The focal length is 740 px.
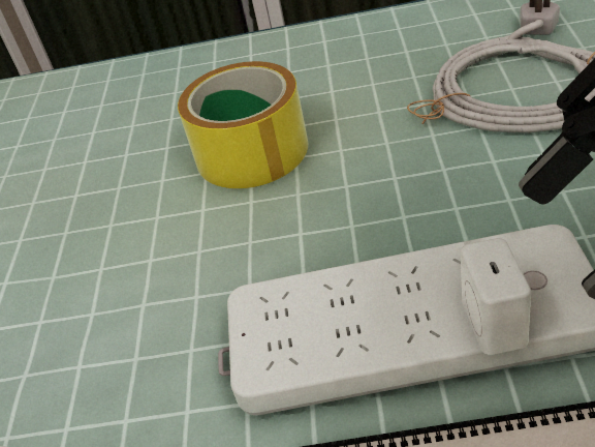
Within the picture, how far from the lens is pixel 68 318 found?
0.532 m

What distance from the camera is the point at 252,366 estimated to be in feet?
1.429

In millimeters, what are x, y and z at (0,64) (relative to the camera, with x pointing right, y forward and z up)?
(-608, 1512, 325)

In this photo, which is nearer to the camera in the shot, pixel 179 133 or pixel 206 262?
pixel 206 262

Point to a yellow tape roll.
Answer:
[223, 108]

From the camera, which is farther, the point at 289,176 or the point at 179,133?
the point at 179,133

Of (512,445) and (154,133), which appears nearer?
(512,445)

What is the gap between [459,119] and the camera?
61.6 cm

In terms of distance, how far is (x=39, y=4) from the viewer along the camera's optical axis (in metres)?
1.470

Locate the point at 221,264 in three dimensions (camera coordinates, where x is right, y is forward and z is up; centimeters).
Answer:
(-5.6, 54.6, -3.0)

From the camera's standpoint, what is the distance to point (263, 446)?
1.399ft

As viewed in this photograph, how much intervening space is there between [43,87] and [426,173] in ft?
1.471

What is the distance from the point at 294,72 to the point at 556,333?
0.408 metres

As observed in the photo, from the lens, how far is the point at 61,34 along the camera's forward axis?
1.507m

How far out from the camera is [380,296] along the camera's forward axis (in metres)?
0.459

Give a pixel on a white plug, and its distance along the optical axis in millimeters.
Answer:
(495, 309), 386 millimeters

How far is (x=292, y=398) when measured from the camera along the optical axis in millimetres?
427

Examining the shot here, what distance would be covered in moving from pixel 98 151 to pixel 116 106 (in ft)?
0.250

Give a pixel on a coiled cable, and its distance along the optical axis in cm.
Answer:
(480, 114), 60.6 cm

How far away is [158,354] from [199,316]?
3.9 centimetres
